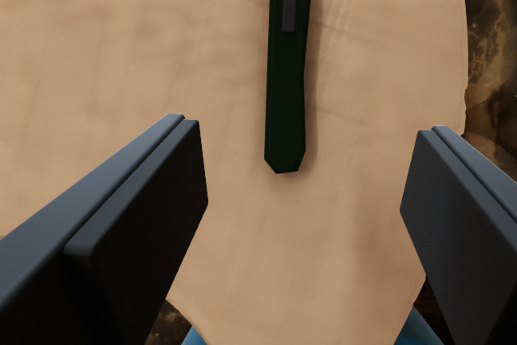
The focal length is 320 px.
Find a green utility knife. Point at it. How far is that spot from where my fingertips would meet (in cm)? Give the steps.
Where the fingertips would meet: pixel (307, 168), depth ≈ 7.6 cm
Green utility knife: pixel (290, 27), depth ≈ 16.8 cm
Forward = object depth - fingertip depth = 16.8 - 7.6 = 9.2 cm
Right of the fingertips ≈ -0.8 cm
Down from the fingertips ≈ -7.4 cm
Distance = sqrt(forward^2 + right^2 + down^2) = sqrt(9.2^2 + (-0.8)^2 + (-7.4)^2) = 11.8 cm
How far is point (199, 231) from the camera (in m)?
0.195
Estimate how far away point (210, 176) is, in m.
0.192
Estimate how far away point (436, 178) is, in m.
0.061
